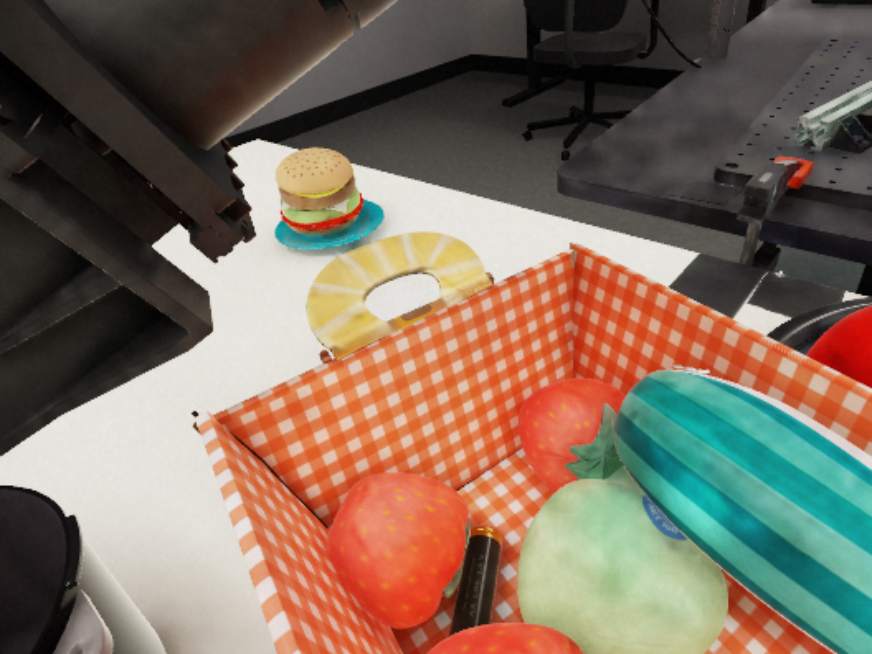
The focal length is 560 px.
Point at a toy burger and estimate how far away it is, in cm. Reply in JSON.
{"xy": [324, 190], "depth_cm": 48.0}
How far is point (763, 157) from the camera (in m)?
0.488
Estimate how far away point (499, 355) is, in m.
0.258
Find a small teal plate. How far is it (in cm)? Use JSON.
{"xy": [367, 223], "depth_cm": 51.8}
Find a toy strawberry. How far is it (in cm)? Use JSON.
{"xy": [372, 539], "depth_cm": 19.4}
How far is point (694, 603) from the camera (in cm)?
16.6
